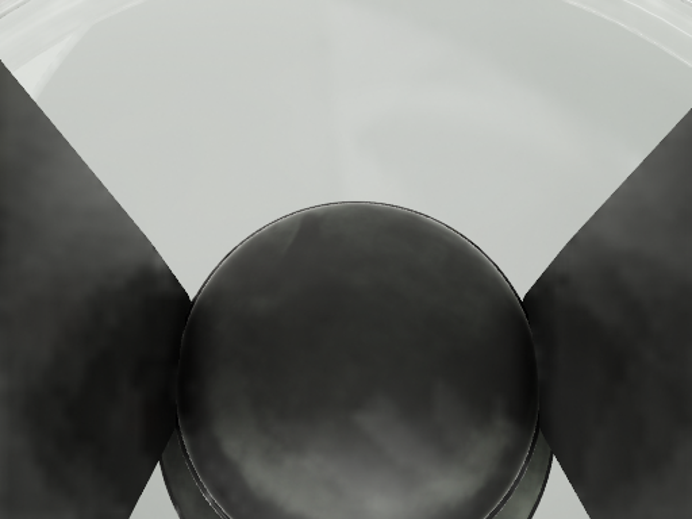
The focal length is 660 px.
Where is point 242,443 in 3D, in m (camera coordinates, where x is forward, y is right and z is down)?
(0.073, -0.011, 0.020)

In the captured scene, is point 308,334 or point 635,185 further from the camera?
point 308,334

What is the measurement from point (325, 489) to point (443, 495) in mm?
13

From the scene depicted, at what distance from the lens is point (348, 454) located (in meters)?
0.071

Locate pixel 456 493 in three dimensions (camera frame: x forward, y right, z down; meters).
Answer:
(0.072, 0.012, 0.026)

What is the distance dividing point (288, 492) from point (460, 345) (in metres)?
0.025

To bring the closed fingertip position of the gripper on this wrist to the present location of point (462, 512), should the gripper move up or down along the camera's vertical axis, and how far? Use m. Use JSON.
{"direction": "down", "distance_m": 0.018}

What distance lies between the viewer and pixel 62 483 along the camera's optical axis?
5.1 centimetres

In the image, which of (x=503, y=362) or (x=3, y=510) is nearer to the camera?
(x=3, y=510)

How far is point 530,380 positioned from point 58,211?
55 millimetres

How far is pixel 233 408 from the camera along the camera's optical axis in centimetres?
7.4

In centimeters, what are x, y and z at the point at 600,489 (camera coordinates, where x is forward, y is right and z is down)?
(6.2, 2.4, 2.2)

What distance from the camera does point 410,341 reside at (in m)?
0.075

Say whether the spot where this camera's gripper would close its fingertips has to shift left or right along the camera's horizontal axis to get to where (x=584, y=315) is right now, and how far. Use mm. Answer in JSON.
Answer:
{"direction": "right", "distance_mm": 23}

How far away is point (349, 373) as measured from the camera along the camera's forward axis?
7.3 cm

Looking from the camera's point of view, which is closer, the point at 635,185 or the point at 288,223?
the point at 635,185

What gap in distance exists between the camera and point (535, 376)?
0.079 meters

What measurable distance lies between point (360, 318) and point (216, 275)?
0.066 ft

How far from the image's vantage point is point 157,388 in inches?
2.82

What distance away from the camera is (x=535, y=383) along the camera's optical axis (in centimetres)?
7.8

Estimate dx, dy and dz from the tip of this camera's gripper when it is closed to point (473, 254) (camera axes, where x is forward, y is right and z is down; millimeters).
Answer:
(-5, 16, -10)

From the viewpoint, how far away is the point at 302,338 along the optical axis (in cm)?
7.5

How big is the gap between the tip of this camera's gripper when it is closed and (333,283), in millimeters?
12
